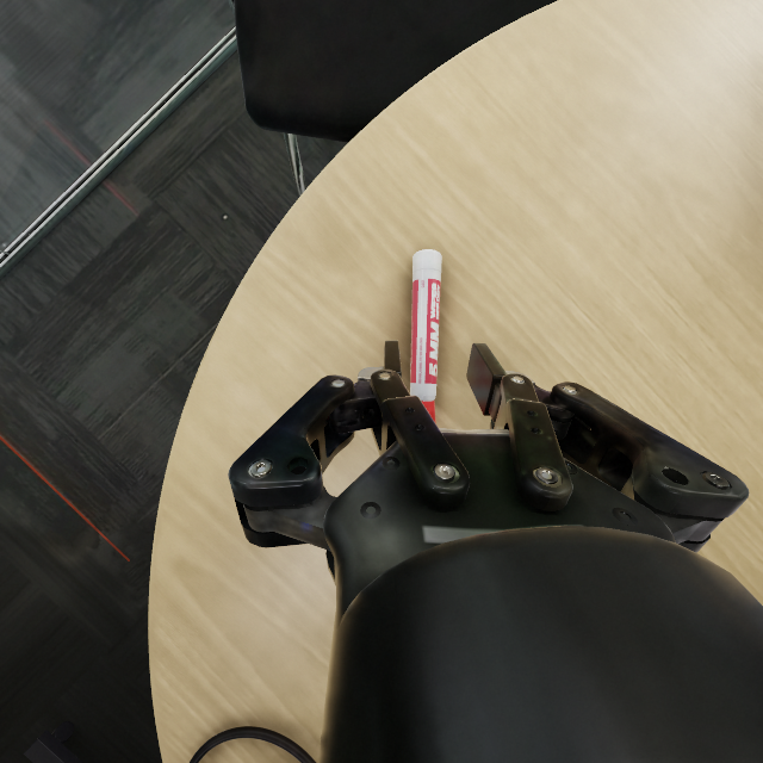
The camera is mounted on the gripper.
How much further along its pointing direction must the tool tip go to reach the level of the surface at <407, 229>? I'd say 76 mm.
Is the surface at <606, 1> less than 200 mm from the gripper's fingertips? No
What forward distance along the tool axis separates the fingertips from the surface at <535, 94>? 123 mm.
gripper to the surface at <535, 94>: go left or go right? The surface at <535, 94>? right.
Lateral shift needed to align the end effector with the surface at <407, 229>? Roughly 11 mm to the left.
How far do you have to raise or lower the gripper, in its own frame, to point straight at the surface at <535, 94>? Shift 135 mm up.
